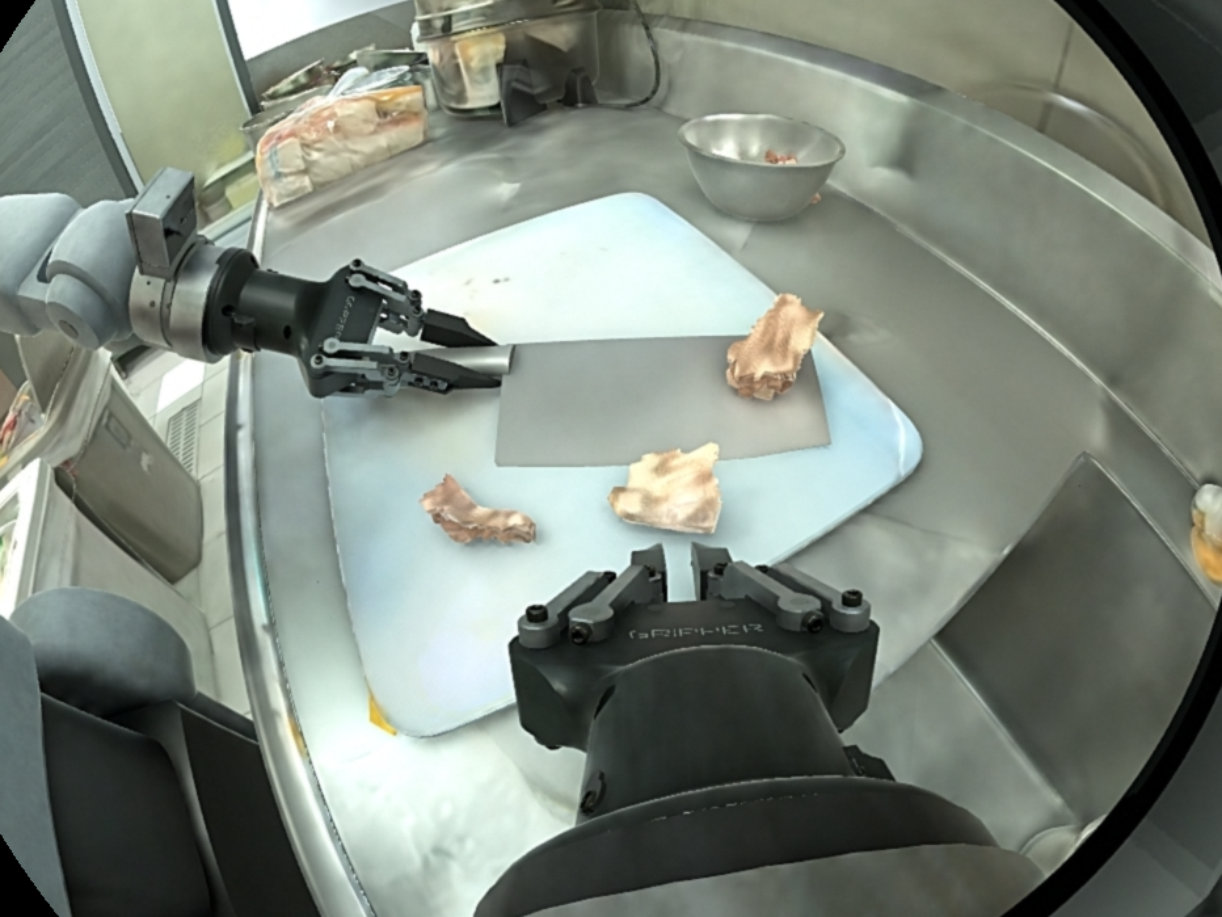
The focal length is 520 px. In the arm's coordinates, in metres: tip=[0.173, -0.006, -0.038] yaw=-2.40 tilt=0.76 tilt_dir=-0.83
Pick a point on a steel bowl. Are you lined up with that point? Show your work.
Steel bowl: pixel (741, 171)
Going straight down, the gripper lands at: (673, 568)
Gap right in the picture ≈ 0.081 m
Gap up in the picture ≈ 0.338 m
Picture right, in the arm's axes = (cos(yaw), sin(yaw)) = (cos(-2.40), sin(-2.40)) = (-0.737, -0.675)
Picture up, in the arm's axes = (-sin(yaw), cos(yaw)) = (0.675, -0.737)
Move = gap right × picture right + gap up × picture up = 0.081 × (-0.737, -0.675) + 0.338 × (0.675, -0.737) = (0.168, -0.304) m
Target = tip + move = (0.173, -0.006) + (0.168, -0.304) = (0.341, -0.310) m
Length of the move = √(0.168² + (-0.304)²) = 0.347 m
Lined up (within 0.02 m)? 0.347 ≥ 0.02, so no
